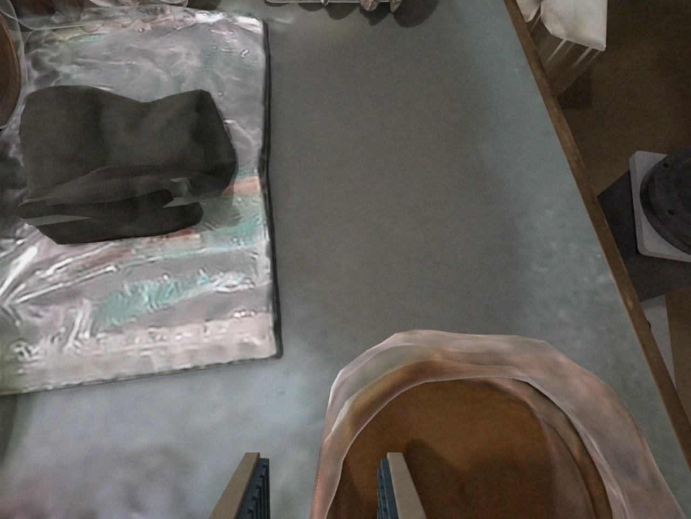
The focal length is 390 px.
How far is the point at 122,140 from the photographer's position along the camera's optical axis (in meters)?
0.266

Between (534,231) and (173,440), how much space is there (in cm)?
27.5

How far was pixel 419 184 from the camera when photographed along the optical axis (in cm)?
29.2

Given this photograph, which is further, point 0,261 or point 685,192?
point 685,192

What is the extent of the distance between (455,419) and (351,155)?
0.217m

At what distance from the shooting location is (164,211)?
233mm

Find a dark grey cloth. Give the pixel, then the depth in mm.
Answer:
(147, 159), 260 mm

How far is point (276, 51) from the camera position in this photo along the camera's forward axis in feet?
1.113

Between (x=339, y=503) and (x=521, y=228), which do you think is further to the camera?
(x=521, y=228)

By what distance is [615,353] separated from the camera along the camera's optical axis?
24.9cm

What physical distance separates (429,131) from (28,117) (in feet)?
0.947

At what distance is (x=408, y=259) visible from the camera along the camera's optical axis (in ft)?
0.890

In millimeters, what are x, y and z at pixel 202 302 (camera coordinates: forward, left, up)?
(253, 93, -28)

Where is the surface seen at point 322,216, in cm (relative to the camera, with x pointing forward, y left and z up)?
(28.3, 1.7, 3.1)

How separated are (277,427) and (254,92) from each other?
0.826ft

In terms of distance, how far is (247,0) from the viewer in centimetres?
36.1

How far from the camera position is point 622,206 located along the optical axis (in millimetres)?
496

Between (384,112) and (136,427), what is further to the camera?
(384,112)
